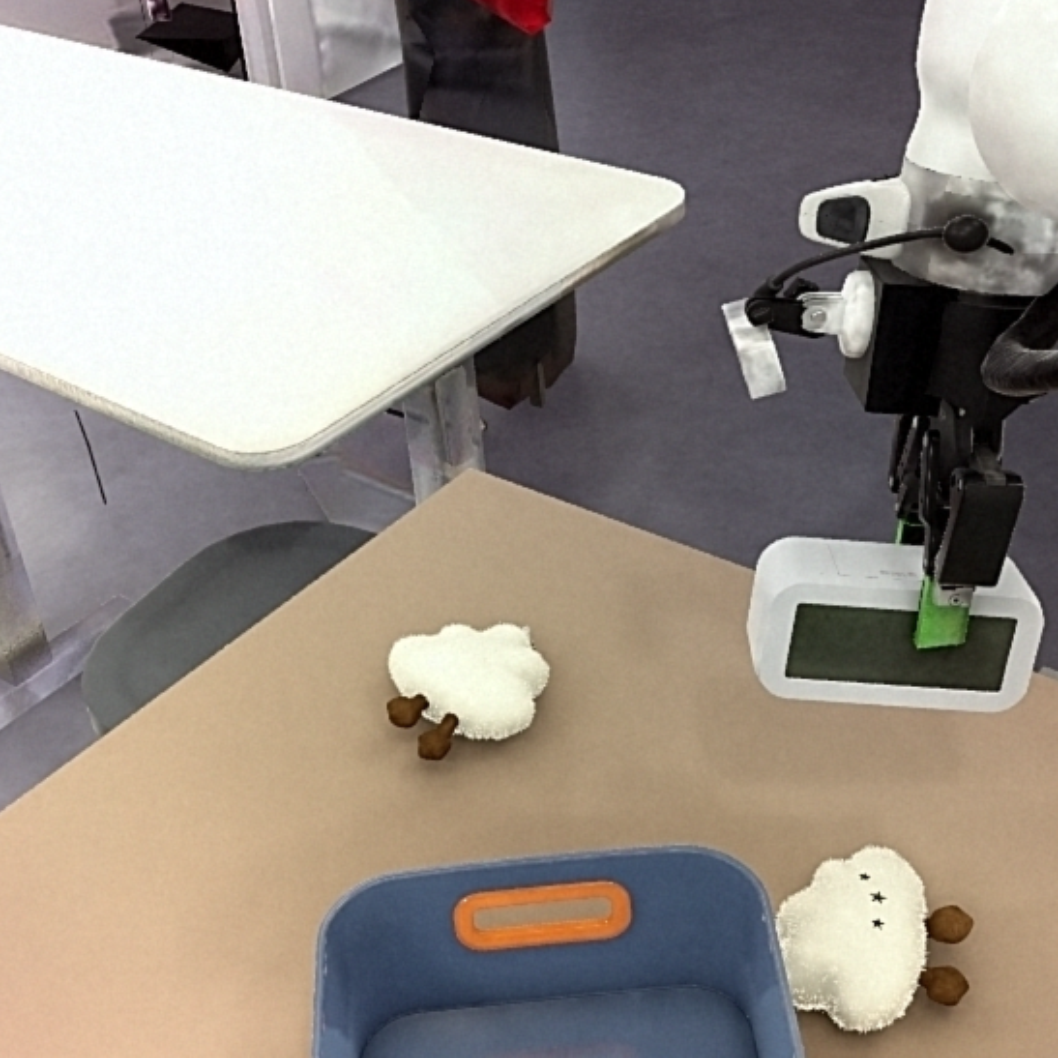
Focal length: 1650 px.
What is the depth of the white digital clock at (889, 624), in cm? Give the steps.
Physical size ≈ 14.0 cm
Endpoints: (748, 614), (1040, 635)
Size in the image = sqrt((1040 - 748)^2 + (635 - 614)^2) = 293 px
Distance from the camera = focal length * physical size / size in the image = 1650 * 14.0 / 293 = 78.8 cm
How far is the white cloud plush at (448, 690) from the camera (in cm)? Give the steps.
Physical size ≈ 9.7 cm
Endpoints: (387, 706), (547, 666)
Size in the image = sqrt((547 - 387)^2 + (706 - 666)^2) = 165 px
Distance from the camera = focal length * physical size / size in the image = 1650 * 9.7 / 165 = 97.0 cm
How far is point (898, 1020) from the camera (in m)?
0.780
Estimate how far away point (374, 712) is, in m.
0.997
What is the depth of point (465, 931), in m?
0.768
